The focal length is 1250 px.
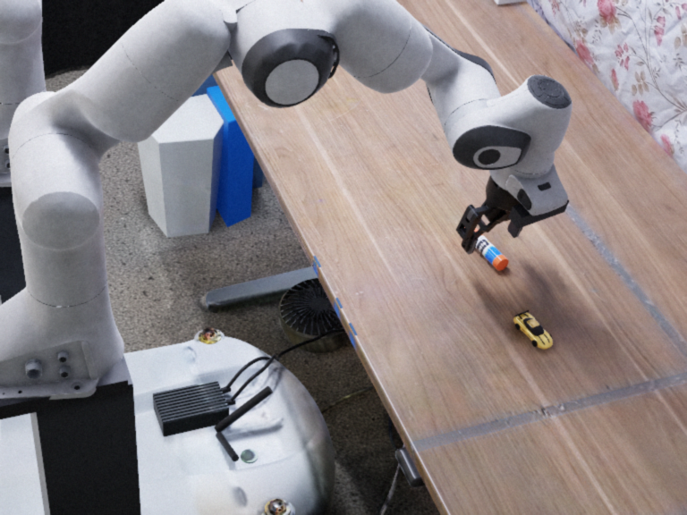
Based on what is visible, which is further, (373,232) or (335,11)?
(373,232)

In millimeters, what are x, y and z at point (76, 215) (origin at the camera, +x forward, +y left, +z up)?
(1508, 322, 51)

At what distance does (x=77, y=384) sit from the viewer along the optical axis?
1.765 metres

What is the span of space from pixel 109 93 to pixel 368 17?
329 millimetres

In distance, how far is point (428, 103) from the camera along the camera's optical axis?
2408 mm

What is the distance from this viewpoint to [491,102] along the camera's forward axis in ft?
5.817

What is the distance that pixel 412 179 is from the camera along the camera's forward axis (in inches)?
87.48

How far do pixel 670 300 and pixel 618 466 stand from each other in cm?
37.9

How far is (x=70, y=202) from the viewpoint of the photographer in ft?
4.925

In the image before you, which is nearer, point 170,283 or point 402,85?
point 402,85

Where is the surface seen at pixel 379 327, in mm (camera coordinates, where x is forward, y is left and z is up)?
(1929, -56, -108)

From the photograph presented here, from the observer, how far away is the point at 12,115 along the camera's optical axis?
205.4cm

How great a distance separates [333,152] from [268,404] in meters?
0.535

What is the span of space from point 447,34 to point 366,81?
3.385 feet

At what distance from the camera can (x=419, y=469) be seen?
1.744 meters

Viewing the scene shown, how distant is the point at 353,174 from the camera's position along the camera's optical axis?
2220 mm

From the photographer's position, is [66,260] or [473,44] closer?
[66,260]
